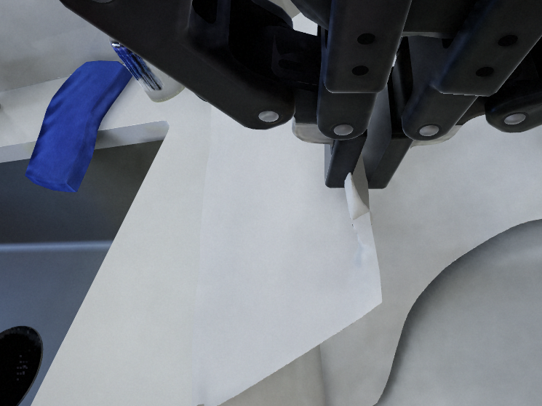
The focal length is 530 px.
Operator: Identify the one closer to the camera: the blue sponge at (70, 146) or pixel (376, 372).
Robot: pixel (376, 372)
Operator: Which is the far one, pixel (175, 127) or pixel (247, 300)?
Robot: Pixel (175, 127) is farther.
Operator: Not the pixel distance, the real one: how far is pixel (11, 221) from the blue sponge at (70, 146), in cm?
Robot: Looks like 27.4 centimetres.
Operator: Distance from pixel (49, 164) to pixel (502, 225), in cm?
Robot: I'd say 33.6 centimetres.
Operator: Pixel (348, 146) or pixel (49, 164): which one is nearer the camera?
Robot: Pixel (348, 146).
